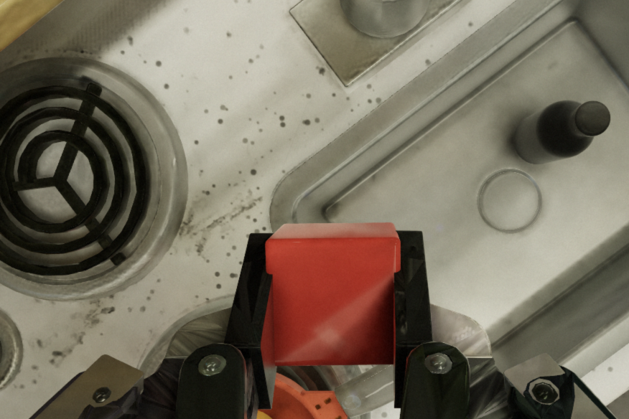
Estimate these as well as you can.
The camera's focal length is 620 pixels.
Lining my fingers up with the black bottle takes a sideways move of 4.3 inches right.
